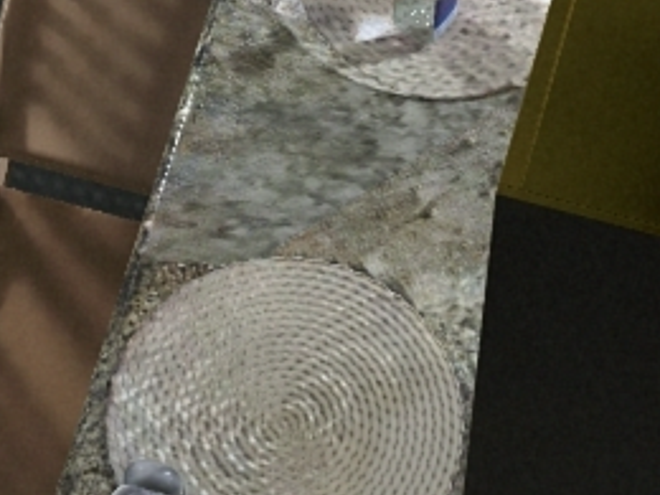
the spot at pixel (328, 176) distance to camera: 4.61 metres
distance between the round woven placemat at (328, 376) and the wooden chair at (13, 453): 0.46 metres
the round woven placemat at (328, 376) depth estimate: 4.52 metres
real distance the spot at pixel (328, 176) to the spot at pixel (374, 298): 0.15 metres
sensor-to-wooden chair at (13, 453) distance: 4.79 metres
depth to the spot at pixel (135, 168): 4.92 metres
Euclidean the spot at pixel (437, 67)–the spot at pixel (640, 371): 1.45 metres
